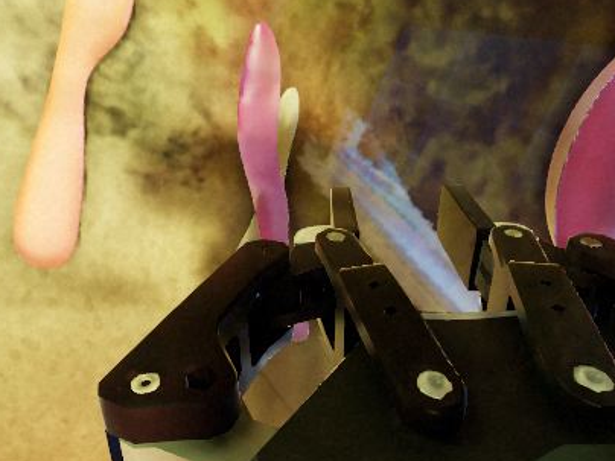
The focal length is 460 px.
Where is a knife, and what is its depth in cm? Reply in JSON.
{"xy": [262, 87], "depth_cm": 20.1}
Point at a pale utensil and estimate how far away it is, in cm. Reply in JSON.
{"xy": [285, 143], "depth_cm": 21.6}
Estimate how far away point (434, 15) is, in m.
0.217
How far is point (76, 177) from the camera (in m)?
0.194
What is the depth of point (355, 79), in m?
0.218
